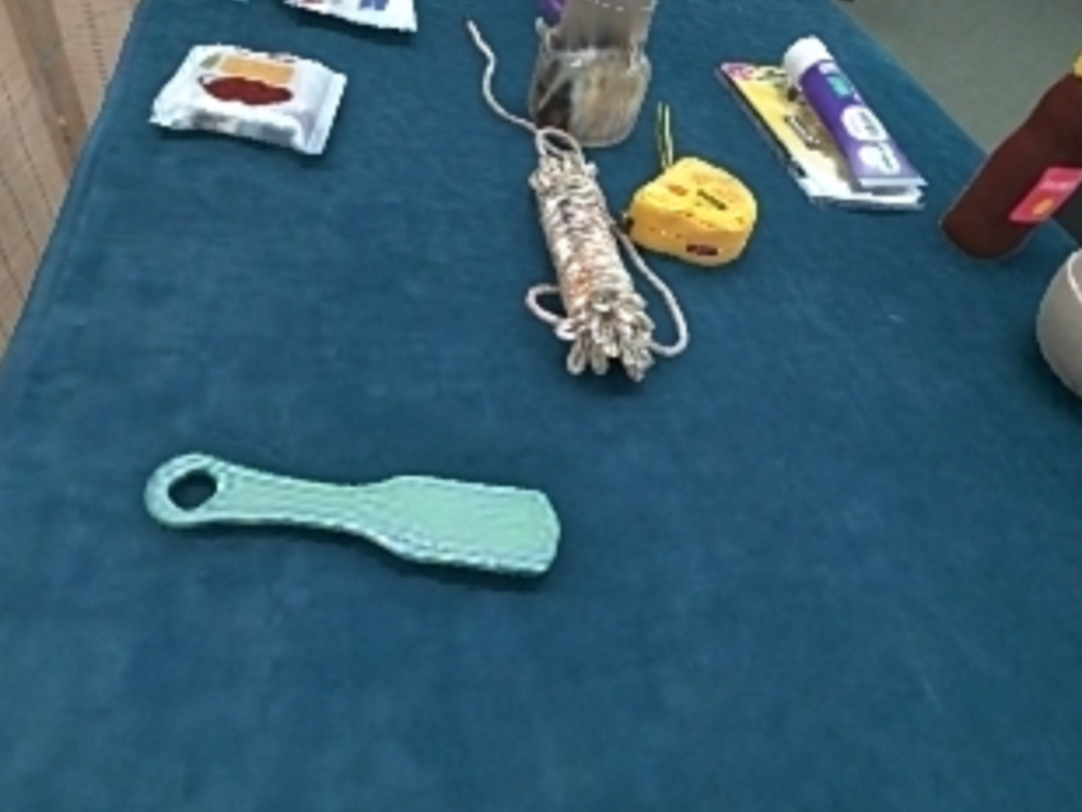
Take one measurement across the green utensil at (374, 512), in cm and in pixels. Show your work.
Actual span ≈ 16.0 cm
Edges: (147, 483), (559, 537)
Span in pixels = √((559 − 147)² + (537 − 483)²) = 416 px
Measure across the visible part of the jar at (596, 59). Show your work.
Actual span ≈ 7.6 cm
Edges: (539, 53), (650, 65)
Span in pixels = √((650 − 539)² + (65 − 53)²) = 112 px
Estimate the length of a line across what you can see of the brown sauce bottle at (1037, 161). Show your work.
Actual span ≈ 5.5 cm
Edges: (1008, 136), (1071, 192)
Span in pixels = √((1071 − 1008)² + (192 − 136)²) = 84 px
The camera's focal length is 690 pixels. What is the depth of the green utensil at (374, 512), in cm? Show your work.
Depth = focal length × actual span ÷ span in pixels = 690 × 16.0 ÷ 416 = 26.5 cm
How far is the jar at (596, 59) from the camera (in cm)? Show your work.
Depth = focal length × actual span ÷ span in pixels = 690 × 7.6 ÷ 112 = 46.8 cm
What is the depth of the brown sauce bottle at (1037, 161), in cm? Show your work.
Depth = focal length × actual span ÷ span in pixels = 690 × 5.5 ÷ 84 = 45.2 cm
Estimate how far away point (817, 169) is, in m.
0.520
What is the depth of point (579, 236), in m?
0.369
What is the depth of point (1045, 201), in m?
0.460
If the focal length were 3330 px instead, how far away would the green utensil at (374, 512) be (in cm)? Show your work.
Depth = focal length × actual span ÷ span in pixels = 3330 × 16.0 ÷ 416 = 128.1 cm
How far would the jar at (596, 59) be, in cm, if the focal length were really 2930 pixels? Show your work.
Depth = focal length × actual span ÷ span in pixels = 2930 × 7.6 ÷ 112 = 198.8 cm
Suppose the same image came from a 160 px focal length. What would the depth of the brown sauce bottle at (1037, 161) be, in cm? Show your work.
Depth = focal length × actual span ÷ span in pixels = 160 × 5.5 ÷ 84 = 10.5 cm
